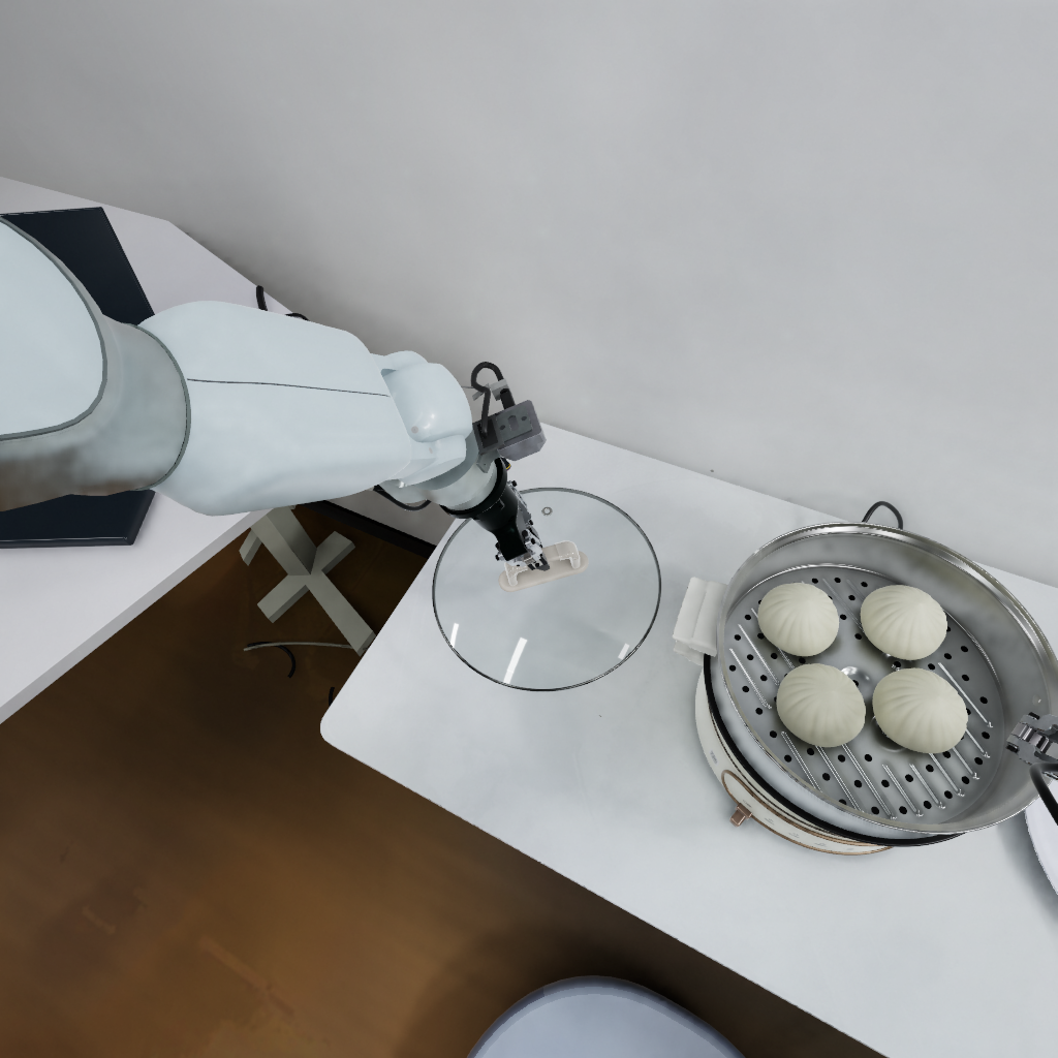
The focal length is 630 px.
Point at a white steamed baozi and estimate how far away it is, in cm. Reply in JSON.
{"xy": [806, 612], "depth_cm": 62.5}
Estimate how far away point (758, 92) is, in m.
0.56
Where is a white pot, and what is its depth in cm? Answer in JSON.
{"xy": [754, 777], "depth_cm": 59.0}
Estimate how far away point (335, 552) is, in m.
1.81
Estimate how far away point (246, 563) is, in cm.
183.0
